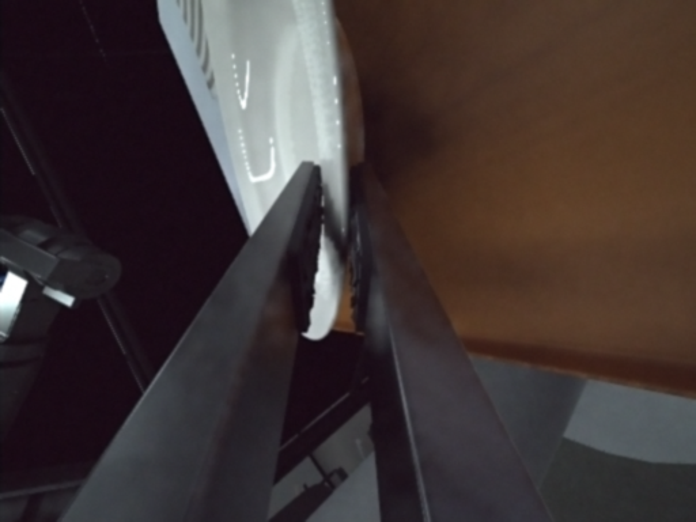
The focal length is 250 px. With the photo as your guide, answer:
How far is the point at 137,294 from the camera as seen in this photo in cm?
106.4

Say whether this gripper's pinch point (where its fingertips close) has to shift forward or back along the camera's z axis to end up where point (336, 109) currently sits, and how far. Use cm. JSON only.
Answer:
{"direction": "back", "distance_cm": 4.1}

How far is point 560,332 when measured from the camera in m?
0.110

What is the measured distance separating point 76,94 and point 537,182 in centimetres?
165.5

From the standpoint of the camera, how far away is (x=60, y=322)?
3.068ft

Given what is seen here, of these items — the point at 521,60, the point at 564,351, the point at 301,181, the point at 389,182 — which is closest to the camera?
the point at 301,181

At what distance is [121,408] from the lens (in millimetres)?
988

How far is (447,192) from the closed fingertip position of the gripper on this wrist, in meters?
0.069

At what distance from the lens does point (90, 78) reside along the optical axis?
3.445ft

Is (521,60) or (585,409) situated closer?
(521,60)

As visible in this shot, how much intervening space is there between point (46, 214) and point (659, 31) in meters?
1.531

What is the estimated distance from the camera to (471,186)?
118 mm

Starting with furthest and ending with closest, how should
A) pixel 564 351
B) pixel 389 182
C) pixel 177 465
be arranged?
pixel 389 182, pixel 564 351, pixel 177 465

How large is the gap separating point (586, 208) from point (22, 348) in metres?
0.573

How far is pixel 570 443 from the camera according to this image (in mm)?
838

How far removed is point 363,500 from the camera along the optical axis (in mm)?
257

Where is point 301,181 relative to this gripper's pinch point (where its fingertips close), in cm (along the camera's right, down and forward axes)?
(-0.8, 0.2, -2.3)

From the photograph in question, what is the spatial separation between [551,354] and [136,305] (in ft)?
4.451

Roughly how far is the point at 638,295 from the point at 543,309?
3.0cm

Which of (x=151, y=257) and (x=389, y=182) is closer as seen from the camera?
(x=389, y=182)

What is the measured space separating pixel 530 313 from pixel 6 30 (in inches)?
72.48

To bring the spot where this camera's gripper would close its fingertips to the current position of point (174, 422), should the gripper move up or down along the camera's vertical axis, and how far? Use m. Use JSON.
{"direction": "down", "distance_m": 0.036}

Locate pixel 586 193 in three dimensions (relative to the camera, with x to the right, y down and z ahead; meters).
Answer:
(0.084, -0.024, 0.087)

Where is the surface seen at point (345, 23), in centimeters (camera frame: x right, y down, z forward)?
(-0.1, -13.4, 14.0)

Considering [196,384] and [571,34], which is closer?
[196,384]

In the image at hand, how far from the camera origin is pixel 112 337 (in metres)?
1.011

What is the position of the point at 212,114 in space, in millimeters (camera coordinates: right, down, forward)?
(-217, -235, 399)
